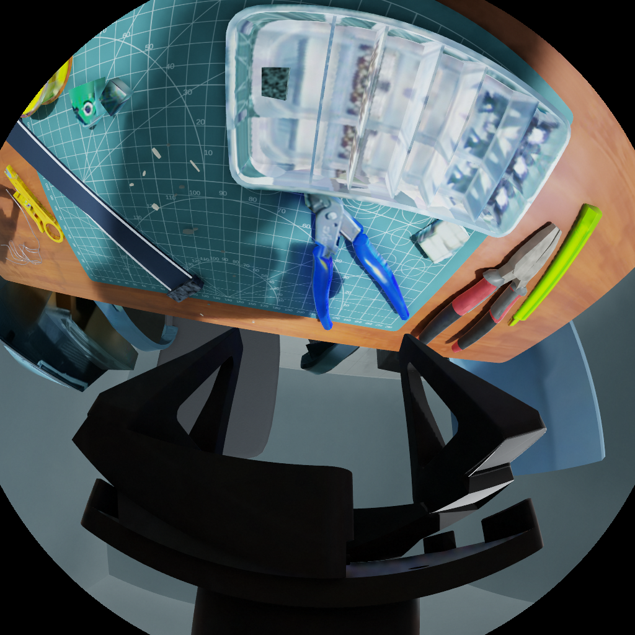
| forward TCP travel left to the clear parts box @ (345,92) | 1.1 cm. |
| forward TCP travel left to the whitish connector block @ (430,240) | 3.5 cm. |
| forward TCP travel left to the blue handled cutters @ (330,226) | 3.5 cm. |
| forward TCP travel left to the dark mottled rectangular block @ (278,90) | 0.7 cm. |
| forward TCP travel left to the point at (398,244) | 4.5 cm. |
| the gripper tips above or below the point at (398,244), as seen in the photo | Below. |
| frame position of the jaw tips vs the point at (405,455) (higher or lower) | Higher. |
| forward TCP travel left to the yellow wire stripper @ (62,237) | 3.4 cm. |
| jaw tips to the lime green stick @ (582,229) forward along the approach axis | 2.3 cm. |
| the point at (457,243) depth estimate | 12.0 cm. |
